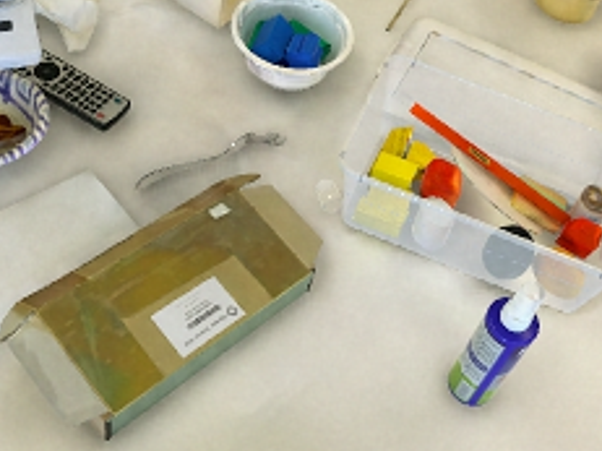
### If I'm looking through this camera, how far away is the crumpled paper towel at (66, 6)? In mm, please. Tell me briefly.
The camera is 1120mm from the crumpled paper towel at (66, 6).

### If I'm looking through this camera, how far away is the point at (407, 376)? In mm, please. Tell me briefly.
The camera is 923mm from the point at (407, 376).

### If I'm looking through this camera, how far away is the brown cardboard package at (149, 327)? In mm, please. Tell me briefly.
The camera is 853mm from the brown cardboard package at (149, 327).

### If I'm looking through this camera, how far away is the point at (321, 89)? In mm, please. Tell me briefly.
The camera is 1142mm from the point at (321, 89).

